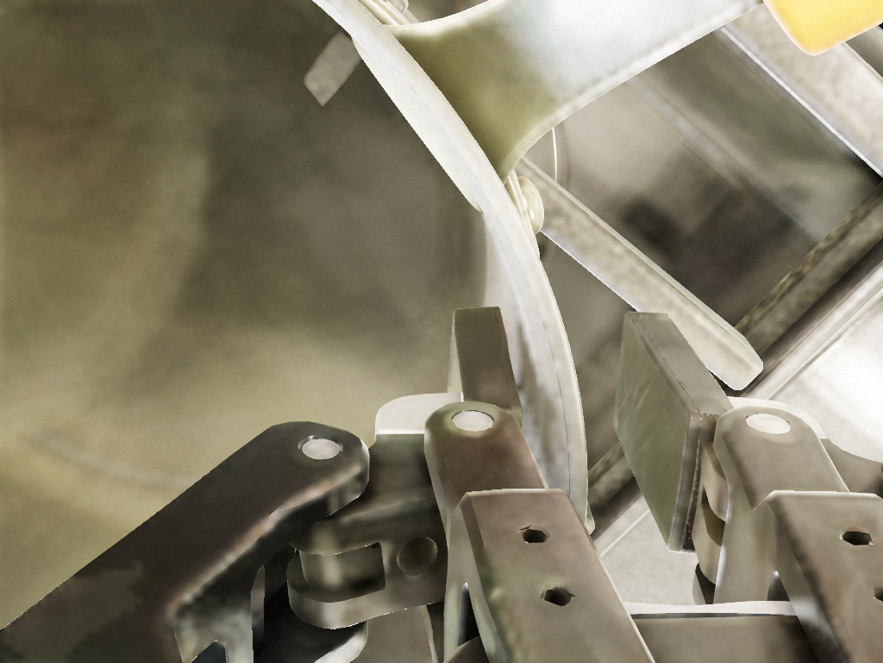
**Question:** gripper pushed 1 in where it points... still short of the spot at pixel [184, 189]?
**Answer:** yes

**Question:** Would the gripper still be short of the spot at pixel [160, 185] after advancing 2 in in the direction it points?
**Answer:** yes

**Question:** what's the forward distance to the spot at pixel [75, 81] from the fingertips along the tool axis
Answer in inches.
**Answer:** approx. 3.3 in

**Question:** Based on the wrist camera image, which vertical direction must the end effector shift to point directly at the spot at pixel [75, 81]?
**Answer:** up

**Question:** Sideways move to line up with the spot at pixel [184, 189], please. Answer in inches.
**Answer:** left by 2.8 in

